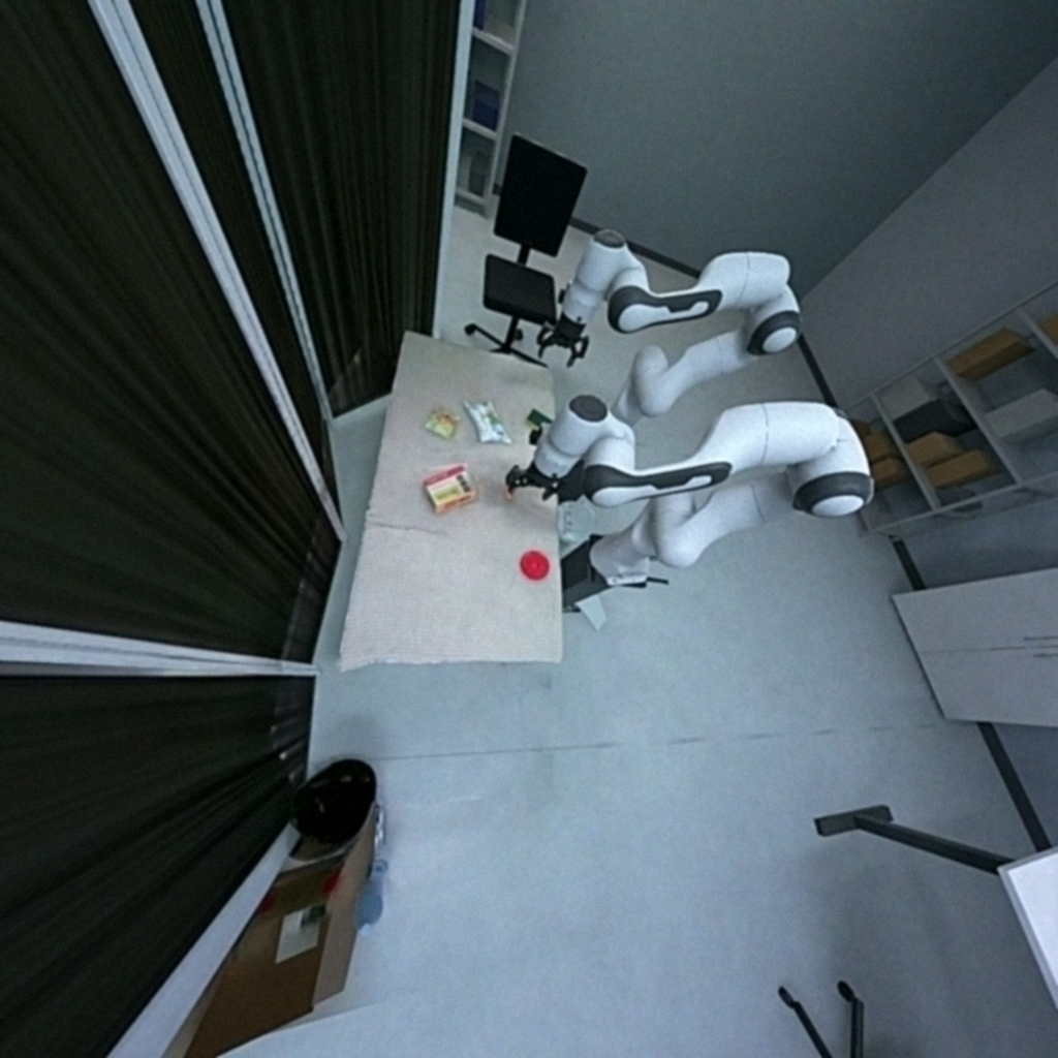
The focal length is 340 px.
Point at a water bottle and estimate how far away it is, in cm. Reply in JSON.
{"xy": [364, 922], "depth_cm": 99.3}
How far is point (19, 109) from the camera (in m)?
0.277
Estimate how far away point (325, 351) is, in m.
1.478
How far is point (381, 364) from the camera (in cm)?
176.1
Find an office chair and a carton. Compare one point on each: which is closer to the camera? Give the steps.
Office chair: pixel (531, 187), depth ≈ 184.0 cm
Carton: pixel (270, 968), depth ≈ 102.1 cm
Compare the depths: 102.1 < 184.0
Closer to the camera: carton
